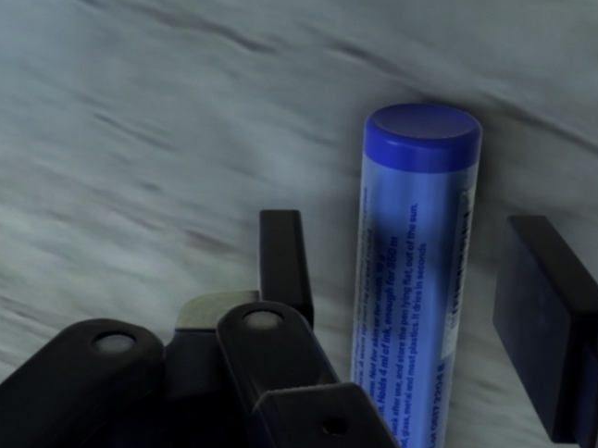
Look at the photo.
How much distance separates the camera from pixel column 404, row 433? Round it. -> Approx. 7 inches
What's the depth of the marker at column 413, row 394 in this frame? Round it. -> Approx. 7 inches
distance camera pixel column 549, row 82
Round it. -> Approx. 7 inches
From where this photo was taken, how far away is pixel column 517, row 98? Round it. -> Approx. 7 inches
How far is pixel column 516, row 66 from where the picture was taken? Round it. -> Approx. 7 inches
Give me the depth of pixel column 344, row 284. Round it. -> Approx. 7 inches
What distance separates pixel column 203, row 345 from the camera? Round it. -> Approx. 5 inches
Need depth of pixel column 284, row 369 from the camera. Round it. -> Approx. 5 inches
